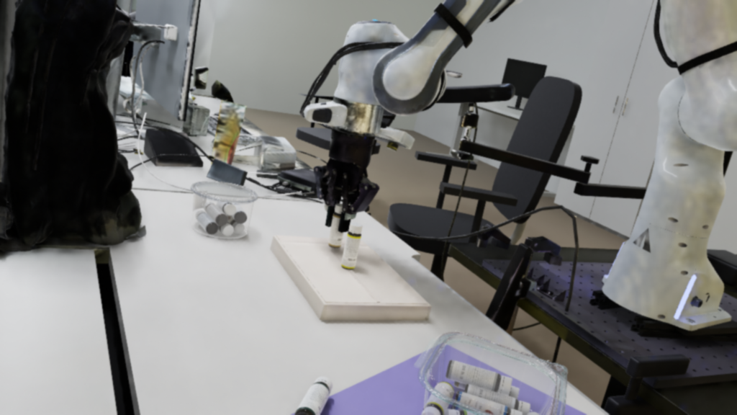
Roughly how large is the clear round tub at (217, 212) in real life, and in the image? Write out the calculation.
Real size ≈ 10.5 cm
Edge pixels: (192, 213), (249, 222)
Apparent size = √((249 - 192)² + (222 - 213)²) = 58 px
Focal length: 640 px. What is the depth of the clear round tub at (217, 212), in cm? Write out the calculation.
Distance from the camera = focal length · real size / apparent size = 640 · 10.5 / 58 = 115.9 cm
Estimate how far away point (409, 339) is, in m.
0.926
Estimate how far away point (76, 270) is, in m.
0.930
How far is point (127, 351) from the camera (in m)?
0.757
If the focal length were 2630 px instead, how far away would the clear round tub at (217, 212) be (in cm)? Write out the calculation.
Distance from the camera = focal length · real size / apparent size = 2630 · 10.5 / 58 = 476.1 cm
